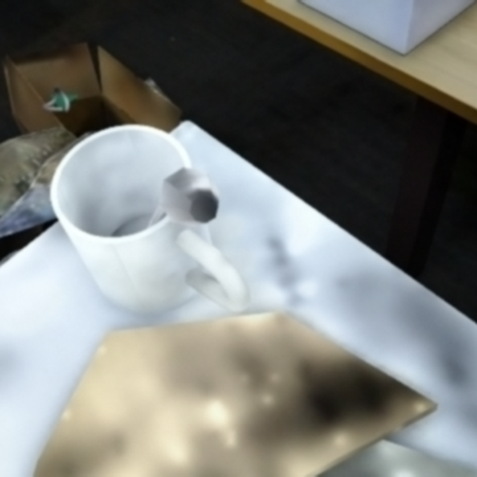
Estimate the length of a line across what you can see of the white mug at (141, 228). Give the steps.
Real size ≈ 10.0 cm
Endpoints: (97, 132), (178, 308)
Size in the image = sqrt((178 - 97)^2 + (308 - 132)^2) = 194 px
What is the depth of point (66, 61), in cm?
155.4
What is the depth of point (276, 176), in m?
1.695
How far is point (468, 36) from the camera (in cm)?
64.3
